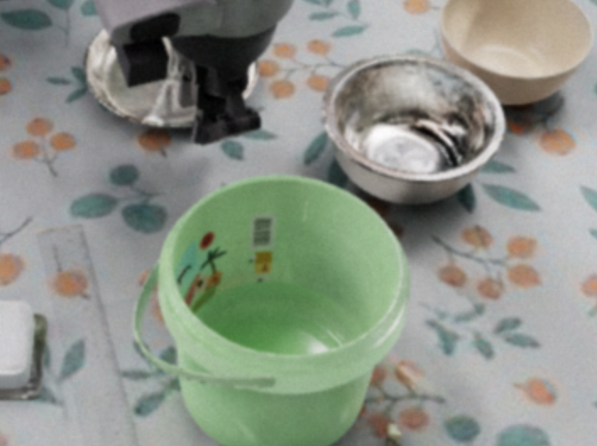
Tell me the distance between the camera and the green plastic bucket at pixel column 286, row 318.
about 0.859 m
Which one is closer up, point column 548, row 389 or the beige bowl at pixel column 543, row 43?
point column 548, row 389
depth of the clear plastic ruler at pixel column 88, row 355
about 0.824 m
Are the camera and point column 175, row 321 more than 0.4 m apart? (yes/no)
yes
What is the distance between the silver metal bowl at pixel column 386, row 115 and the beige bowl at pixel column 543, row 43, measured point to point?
about 0.158 m
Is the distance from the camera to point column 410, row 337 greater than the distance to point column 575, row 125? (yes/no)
no
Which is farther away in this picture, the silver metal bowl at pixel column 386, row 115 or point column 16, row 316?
the silver metal bowl at pixel column 386, row 115
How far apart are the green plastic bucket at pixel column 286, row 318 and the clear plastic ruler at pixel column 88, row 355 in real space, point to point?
about 0.135 m
